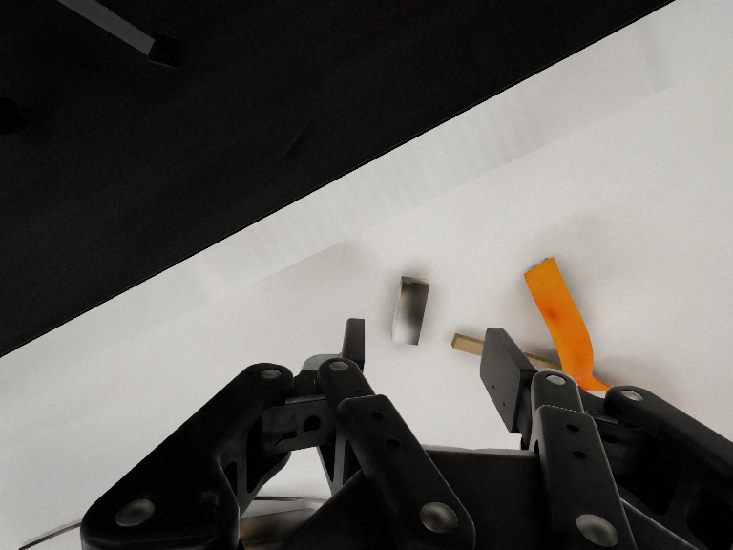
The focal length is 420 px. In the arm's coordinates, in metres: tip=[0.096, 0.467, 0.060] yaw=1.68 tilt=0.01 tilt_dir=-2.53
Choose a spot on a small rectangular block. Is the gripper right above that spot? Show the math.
Small rectangular block: at (413, 313)
Spot straight below the gripper: (410, 306)
Gap right in the picture ≈ 0.002 m
Gap up in the picture ≈ -0.004 m
Picture right, in the arm's axes = (cos(yaw), sin(yaw)) = (cos(1.68), sin(1.68)) = (-0.109, 0.994)
Picture up, in the arm's axes = (-sin(yaw), cos(yaw)) = (-0.994, -0.109)
Move = gap right · picture right + gap up · picture up = 0.002 · (-0.109, 0.994) + (-0.004) · (-0.994, -0.109) = (0.004, 0.002) m
Goal = tip + move = (0.096, 0.467) + (0.004, 0.002) = (0.100, 0.469) m
Length of the move = √(0.004² + 0.002²) = 0.004 m
Lined up (within 0.02 m)? 0.004 < 0.02, so yes
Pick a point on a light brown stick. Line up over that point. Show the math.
Light brown stick: at (473, 348)
Spot straight below the gripper: (410, 306)
Gap right in the picture ≈ 0.035 m
Gap up in the picture ≈ -0.022 m
Picture right, in the arm's axes = (cos(yaw), sin(yaw)) = (cos(1.68), sin(1.68)) = (-0.109, 0.994)
Picture up, in the arm's axes = (-sin(yaw), cos(yaw)) = (-0.994, -0.109)
Move = gap right · picture right + gap up · picture up = 0.035 · (-0.109, 0.994) + (-0.022) · (-0.994, -0.109) = (0.018, 0.037) m
Goal = tip + move = (0.096, 0.467) + (0.018, 0.037) = (0.114, 0.504) m
Length of the move = √(0.018² + 0.037²) = 0.041 m
Lined up before the move (within 0.02 m)? 0.041 ≥ 0.02, so no
